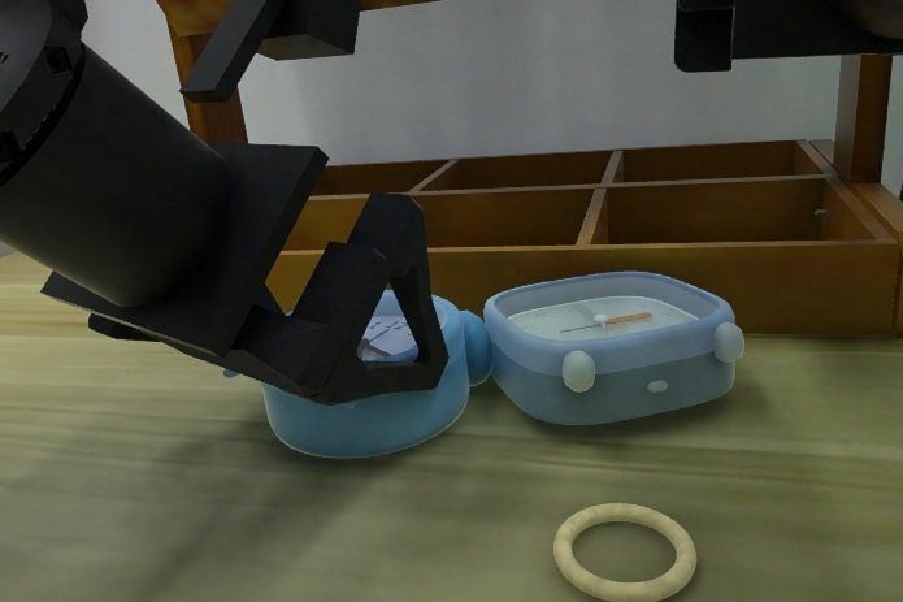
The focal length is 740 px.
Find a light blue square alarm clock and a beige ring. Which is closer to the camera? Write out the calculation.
Light blue square alarm clock: at (620, 316), depth ≈ 29.4 cm
Beige ring: at (568, 562), depth ≈ 20.9 cm
Depths: 20.9 < 29.4
Closer: beige ring
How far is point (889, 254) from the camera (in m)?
0.32
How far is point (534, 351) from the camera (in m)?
0.27
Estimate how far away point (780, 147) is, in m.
0.55
